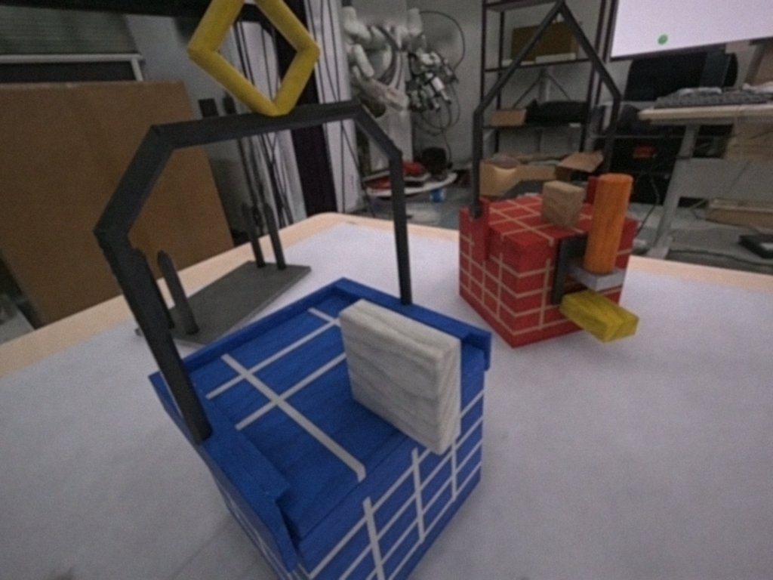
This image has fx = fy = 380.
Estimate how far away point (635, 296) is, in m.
0.254
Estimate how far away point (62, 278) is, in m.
1.311
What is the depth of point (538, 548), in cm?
12.6
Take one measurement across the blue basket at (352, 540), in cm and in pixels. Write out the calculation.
Actual span ≈ 7.9 cm
Edge pixels: (156, 365), (408, 241)
Span in the image = √((408 - 156)² + (365 - 241)²) = 281 px
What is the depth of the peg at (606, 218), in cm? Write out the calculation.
Actual span ≈ 4.5 cm
Edge pixels: (596, 271), (616, 174)
Span in the image = √((616 - 596)² + (271 - 174)²) = 99 px
Depth = focal length · actual span / span in the image = 380 · 4.5 / 99 = 17.3 cm
